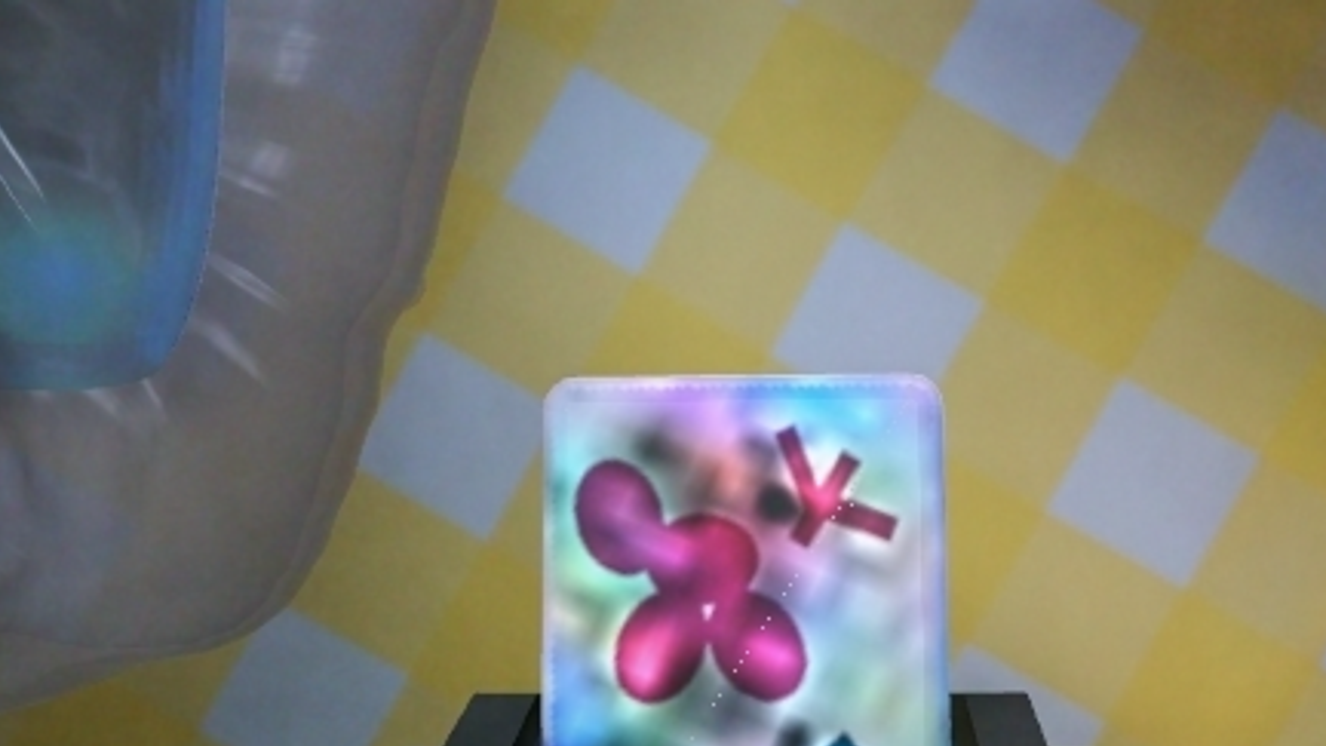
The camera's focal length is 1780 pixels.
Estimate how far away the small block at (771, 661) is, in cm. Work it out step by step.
Actual size ≈ 3.0 cm
Endpoints: (544, 661), (948, 661)
Size in pixels = 948 − 544 = 404 px
Depth = focal length × actual size / size in pixels = 1780 × 3.0 / 404 = 13.2 cm
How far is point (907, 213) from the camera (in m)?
0.311
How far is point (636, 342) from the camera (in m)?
0.312
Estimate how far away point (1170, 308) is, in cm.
31.0
